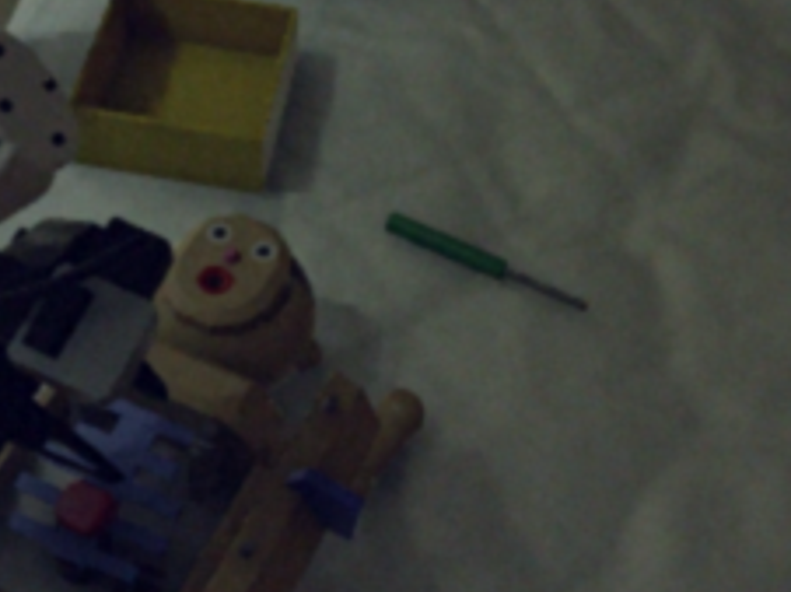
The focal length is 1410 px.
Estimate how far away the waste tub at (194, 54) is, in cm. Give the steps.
Physical span ≈ 13.8 cm
Edges: (80, 67), (286, 103)
Apparent span = sqrt((286 - 80)^2 + (103 - 67)^2) = 209 px
Distance = focal length * physical span / apparent span = 1410 * 13.8 / 209 = 93.1 cm
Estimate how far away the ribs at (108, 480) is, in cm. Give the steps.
Physical span ≈ 8.4 cm
Edges: (69, 560), (144, 410)
Apparent span = sqrt((144 - 69)^2 + (560 - 410)^2) = 168 px
Distance = focal length * physical span / apparent span = 1410 * 8.4 / 168 = 70.5 cm
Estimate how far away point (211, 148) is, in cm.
92.6
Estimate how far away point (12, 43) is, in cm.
52.5
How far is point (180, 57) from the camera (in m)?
1.019
